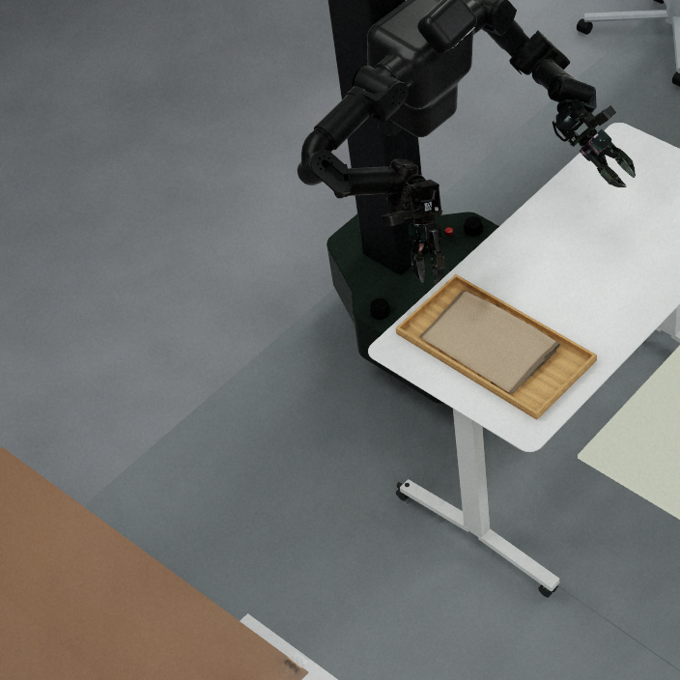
1. What's the z-distance of the wooden tray wall at <491, 387> from the camera? A rough figure will do.
Depth: 4.3 metres.
2. What's the length of the vector from the wooden tray wall at <491, 387> to pixel <310, 249>? A rough figure will do.
That's roughly 1.7 metres.
3. depth of the brown towel at <496, 351>
A rough figure will do.
The brown towel at <496, 351> sits about 4.3 metres away.
4. Checking: how far is pixel <187, 414> from my camera right now? A rough figure will do.
About 5.4 metres.
